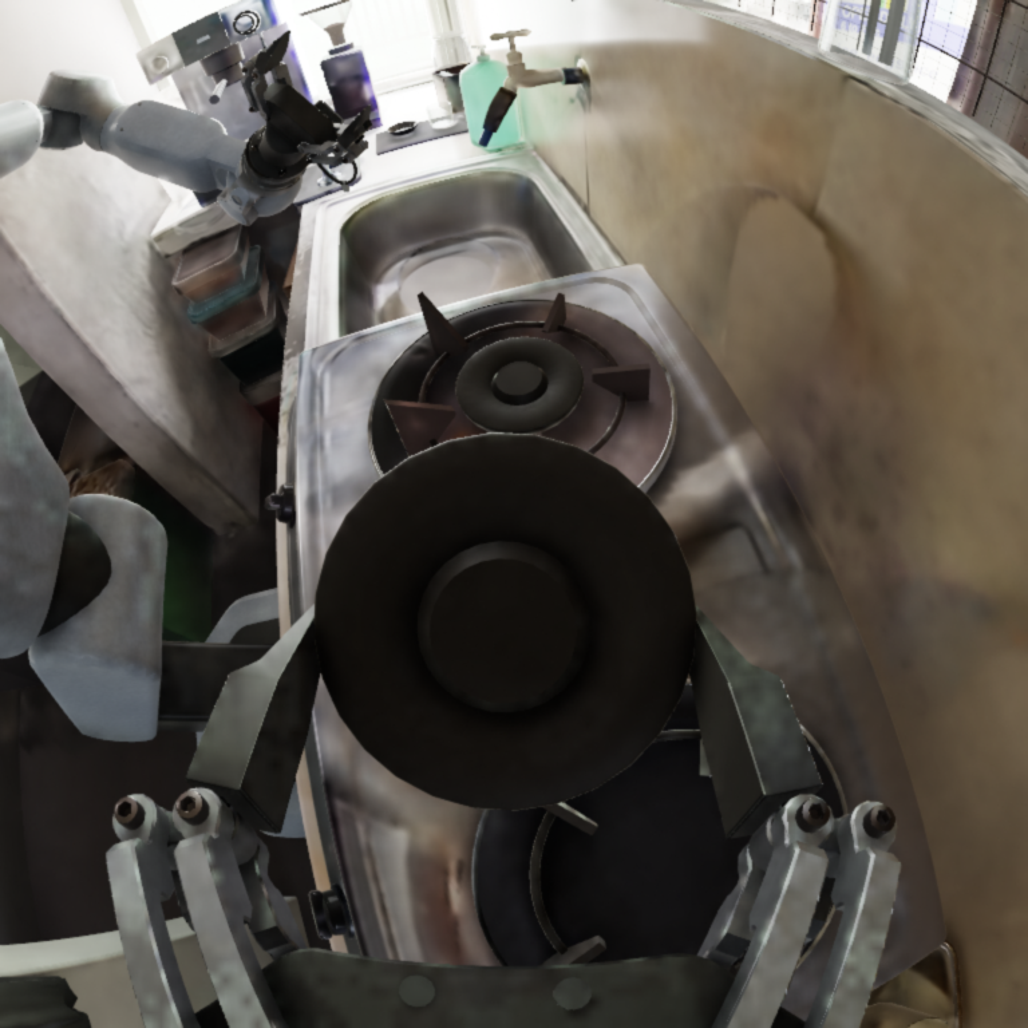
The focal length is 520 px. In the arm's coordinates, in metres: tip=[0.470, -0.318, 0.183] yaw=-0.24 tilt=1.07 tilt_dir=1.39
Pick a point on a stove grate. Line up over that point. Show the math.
Stove grate: at (624, 379)
Going straight down, the gripper lands at: (543, 684)
Error right in the image ≈ 0.061 m
Error up in the image ≈ 0.189 m
Image right, in the arm's axes = (cos(yaw), sin(yaw)) = (cos(-0.24), sin(-0.24)) = (0.971, -0.238)
Image up, in the arm's axes = (-sin(yaw), cos(yaw)) = (0.238, 0.971)
Move = error right × image right + error up × image up = 0.061 × (0.971, -0.238) + 0.189 × (0.238, 0.971) = (0.104, 0.169) m
Goal = tip + move = (0.470, -0.318) + (0.104, 0.169) = (0.574, -0.149) m
Length of the move = √(0.104² + 0.169²) = 0.198 m
Lined up before moving (within 0.02 m)? 0.198 ≥ 0.02, so no
